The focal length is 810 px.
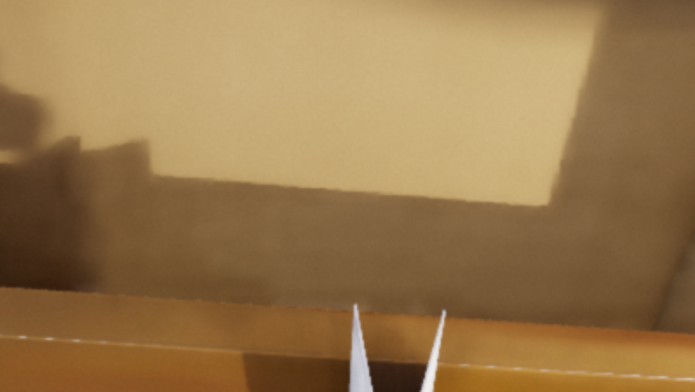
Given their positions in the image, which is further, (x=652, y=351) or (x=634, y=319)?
(x=634, y=319)

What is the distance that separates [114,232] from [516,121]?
18.0 centimetres

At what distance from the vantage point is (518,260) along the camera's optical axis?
35.7 centimetres

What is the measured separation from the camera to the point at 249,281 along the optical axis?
0.374 metres

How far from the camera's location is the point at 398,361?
0.735 feet

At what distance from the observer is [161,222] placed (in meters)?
0.355

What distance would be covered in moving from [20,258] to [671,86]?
0.946 ft

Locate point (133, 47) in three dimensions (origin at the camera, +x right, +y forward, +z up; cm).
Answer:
(-7.8, 30.5, 5.4)

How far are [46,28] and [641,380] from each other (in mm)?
237

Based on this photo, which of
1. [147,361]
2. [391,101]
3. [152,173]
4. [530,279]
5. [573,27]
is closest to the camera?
[147,361]

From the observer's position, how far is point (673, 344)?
0.769 feet

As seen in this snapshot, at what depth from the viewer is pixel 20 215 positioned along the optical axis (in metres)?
0.357

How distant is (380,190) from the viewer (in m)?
0.338

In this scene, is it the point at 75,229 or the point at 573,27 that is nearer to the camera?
the point at 573,27

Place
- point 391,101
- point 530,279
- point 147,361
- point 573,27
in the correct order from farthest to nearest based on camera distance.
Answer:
point 530,279 → point 391,101 → point 573,27 → point 147,361

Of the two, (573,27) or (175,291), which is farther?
(175,291)

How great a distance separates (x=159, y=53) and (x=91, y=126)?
0.046 meters

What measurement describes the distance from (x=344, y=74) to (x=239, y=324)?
11.5 centimetres

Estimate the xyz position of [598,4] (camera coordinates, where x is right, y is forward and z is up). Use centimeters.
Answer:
(8.8, 28.2, 6.7)

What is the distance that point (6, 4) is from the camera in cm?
29.7

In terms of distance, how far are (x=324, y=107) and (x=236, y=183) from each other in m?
0.054

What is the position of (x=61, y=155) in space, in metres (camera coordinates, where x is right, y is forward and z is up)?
(-0.116, 0.337, 0.016)

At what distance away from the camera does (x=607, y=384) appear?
8.89 inches
